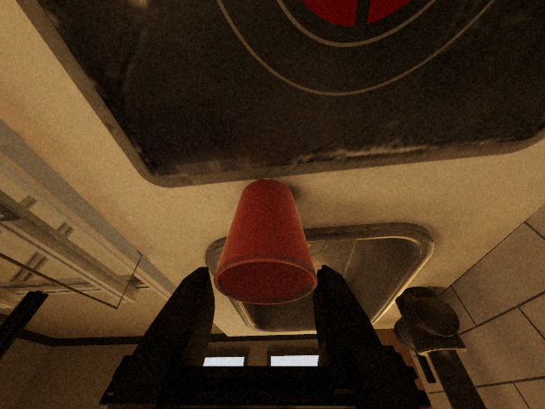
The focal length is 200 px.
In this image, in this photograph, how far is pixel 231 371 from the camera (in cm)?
6.7

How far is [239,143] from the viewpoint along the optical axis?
0.092 metres

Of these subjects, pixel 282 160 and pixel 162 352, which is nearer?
pixel 162 352

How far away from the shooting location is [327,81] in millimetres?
75

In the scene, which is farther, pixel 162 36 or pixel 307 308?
pixel 307 308

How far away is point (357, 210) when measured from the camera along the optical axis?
13.0 cm

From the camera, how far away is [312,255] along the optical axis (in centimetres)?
29.3

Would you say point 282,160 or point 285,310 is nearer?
point 282,160

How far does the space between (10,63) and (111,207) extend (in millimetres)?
75

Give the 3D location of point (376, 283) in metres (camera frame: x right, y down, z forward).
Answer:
(0.123, 0.093, 0.243)

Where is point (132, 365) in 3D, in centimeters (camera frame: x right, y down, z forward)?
(-4.3, 4.9, 6.1)

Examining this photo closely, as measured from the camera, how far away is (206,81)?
0.075 metres

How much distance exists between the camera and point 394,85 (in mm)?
77

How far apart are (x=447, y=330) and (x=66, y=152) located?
0.294m

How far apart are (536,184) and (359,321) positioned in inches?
5.29

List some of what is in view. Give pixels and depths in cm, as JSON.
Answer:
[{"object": "red cup", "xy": [254, 263], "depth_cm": 11.0}]

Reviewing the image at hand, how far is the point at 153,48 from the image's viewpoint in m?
0.068

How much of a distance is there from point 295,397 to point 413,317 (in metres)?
0.189
